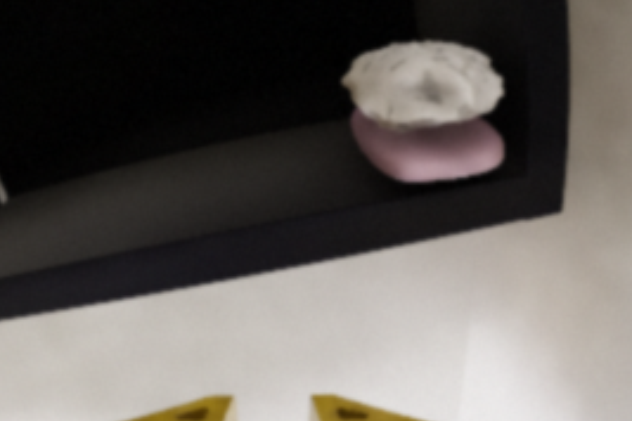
How far left/right, up/down and in/out from the fingertips is pixel (377,112)? In inches, please. Format: JSON Count right and up and forward as positive.
Answer:
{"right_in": 1.1, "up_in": 2.2, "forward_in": 2.2}
